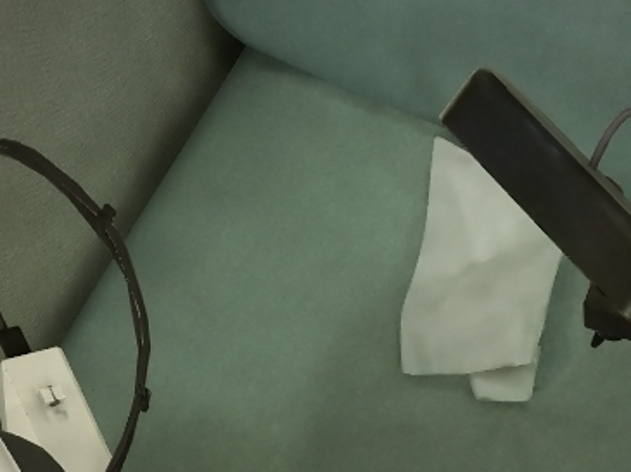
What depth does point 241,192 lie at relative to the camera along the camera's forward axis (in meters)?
2.576

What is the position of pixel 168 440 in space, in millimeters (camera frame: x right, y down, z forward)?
(-103, 143, 2496)

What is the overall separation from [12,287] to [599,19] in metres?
0.465

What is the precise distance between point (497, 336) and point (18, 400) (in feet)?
1.967

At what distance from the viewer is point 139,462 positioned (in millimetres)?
2492

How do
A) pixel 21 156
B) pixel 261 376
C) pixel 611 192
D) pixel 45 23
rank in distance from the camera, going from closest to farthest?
pixel 611 192, pixel 21 156, pixel 45 23, pixel 261 376

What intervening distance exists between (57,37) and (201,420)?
0.998 feet

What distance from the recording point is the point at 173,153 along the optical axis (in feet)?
8.736

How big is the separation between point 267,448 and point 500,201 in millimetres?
239

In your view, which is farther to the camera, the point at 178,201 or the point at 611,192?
the point at 178,201

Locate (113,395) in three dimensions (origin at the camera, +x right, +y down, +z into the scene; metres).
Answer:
(-0.143, 0.112, 2.519)

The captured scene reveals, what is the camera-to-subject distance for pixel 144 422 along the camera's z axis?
2505 millimetres

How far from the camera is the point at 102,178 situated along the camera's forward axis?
2.549 m

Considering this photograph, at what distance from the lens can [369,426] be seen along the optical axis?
2.480 meters

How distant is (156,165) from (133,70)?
0.132 m

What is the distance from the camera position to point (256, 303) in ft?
8.313

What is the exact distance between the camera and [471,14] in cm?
237.1

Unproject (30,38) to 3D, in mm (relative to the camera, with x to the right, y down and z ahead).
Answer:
(-187, -129, 2332)

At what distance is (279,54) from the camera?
8.410 feet

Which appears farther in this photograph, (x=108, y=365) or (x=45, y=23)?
(x=108, y=365)

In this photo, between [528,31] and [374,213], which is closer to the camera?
[528,31]

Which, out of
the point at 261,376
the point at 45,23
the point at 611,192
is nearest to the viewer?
the point at 611,192

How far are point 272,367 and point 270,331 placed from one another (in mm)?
28
